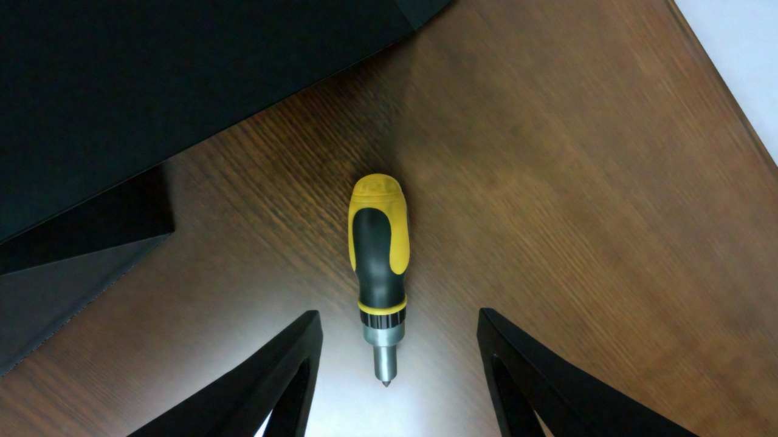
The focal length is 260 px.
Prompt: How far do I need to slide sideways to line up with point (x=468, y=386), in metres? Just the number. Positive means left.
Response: -0.045

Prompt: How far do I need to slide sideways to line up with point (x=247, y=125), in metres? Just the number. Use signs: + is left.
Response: 0.077

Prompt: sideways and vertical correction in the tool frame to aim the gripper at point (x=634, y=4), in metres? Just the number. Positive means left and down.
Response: -0.126, -0.125

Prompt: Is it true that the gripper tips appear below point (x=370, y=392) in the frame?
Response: no

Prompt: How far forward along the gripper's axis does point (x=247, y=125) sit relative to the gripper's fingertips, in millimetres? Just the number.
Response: 67

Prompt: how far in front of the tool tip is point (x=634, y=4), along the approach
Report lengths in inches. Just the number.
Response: 4.0

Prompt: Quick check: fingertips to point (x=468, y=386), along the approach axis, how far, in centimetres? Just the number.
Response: 3.7

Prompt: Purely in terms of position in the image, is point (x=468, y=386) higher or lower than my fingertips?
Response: lower

